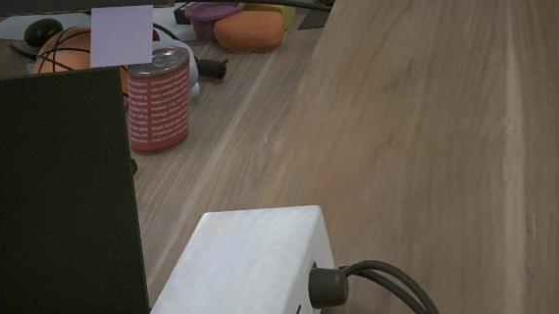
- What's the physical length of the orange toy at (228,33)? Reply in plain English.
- End to end, the orange toy at (228,33) spans about 0.100m.
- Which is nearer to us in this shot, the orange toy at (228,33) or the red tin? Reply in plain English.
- Depth-wise, of the orange toy at (228,33) and the red tin, the nearer is the red tin.
